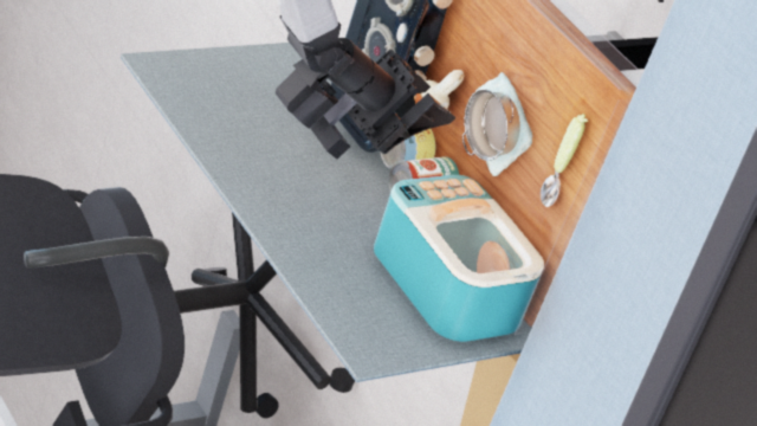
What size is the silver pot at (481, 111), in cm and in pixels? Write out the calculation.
Actual size ≈ 9.8 cm
Edges: (488, 160), (495, 92)
Size in the image = sqrt((495 - 488)^2 + (160 - 92)^2) = 68 px
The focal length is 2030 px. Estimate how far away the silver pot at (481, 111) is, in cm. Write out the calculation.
Distance = focal length * actual size / size in the image = 2030 * 9.8 / 68 = 292.6 cm
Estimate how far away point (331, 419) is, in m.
4.64
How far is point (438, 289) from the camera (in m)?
2.75
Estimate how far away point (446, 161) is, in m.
2.95
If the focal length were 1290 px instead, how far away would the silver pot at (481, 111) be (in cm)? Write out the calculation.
Distance = focal length * actual size / size in the image = 1290 * 9.8 / 68 = 185.9 cm
